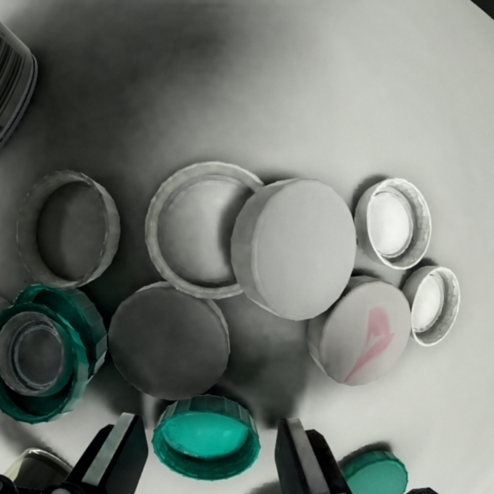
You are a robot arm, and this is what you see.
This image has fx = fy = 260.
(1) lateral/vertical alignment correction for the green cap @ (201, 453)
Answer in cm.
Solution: 0.4 cm left, 1.8 cm down
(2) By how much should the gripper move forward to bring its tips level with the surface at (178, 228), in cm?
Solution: approx. 0.7 cm
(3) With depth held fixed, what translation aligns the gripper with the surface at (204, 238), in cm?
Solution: 0.1 cm left, 7.2 cm up
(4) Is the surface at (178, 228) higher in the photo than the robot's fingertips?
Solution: yes
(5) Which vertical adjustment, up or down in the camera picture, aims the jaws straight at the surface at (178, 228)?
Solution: up
